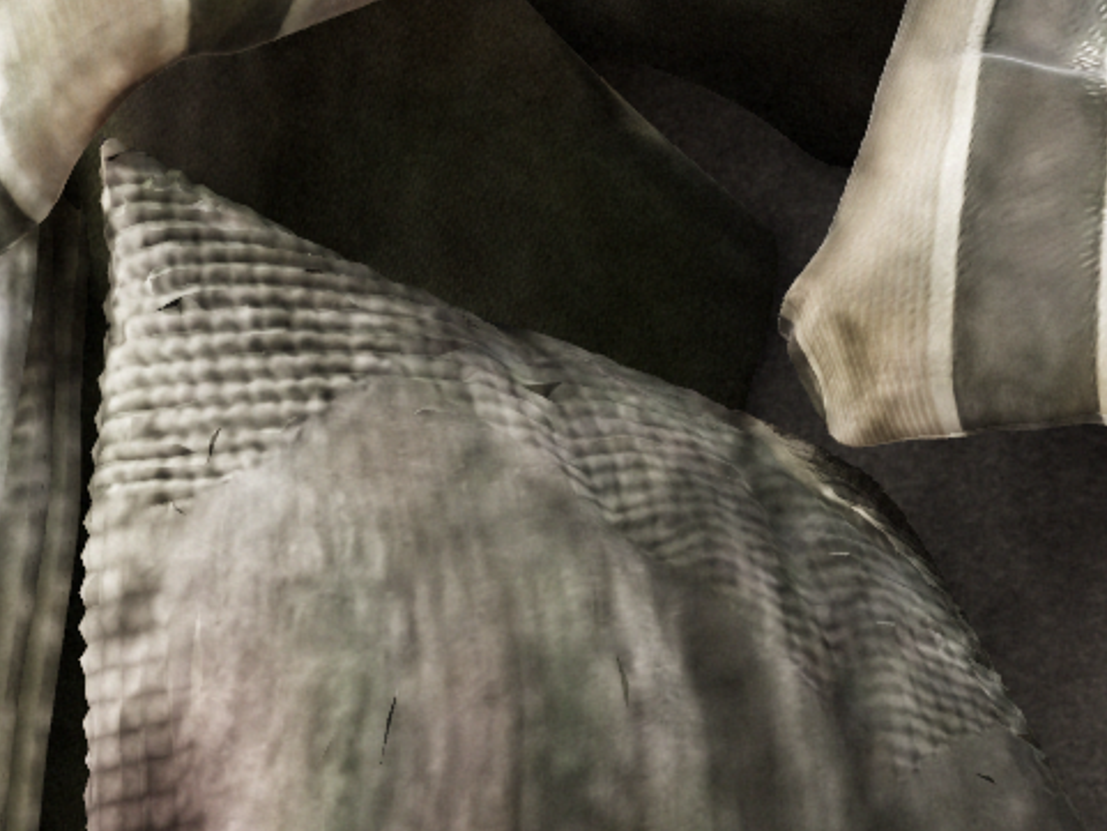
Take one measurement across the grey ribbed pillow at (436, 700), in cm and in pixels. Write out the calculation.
Real size ≈ 41.9 cm
Edge pixels: (85, 684), (1030, 728)
Size in pixels = √((1030 - 85)² + (728 - 684)²) = 946 px
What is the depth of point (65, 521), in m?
1.40
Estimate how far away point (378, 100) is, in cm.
148.6
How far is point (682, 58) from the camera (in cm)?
169.0
